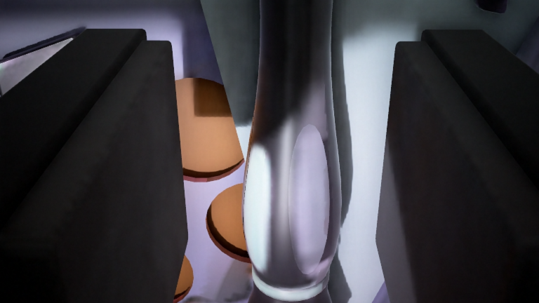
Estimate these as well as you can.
Seen from the wrist camera, the spot at pixel x=358, y=8 is offset from the fingertips by 11 millimetres right.
Measured sideways from the fingers, the position of the spot at pixel x=307, y=217 is 4 millimetres right.
The forward distance from the fingertips along the gripper's axis to the spot at pixel x=307, y=217 is 8 millimetres.
From the end effector fingertips to the spot at pixel x=302, y=72 it is 12 millimetres.
In my own camera frame, to point at the spot at pixel x=307, y=217 I have to go down.
In the camera picture, the jaws need to travel toward the spot at pixel x=358, y=8 by going up.
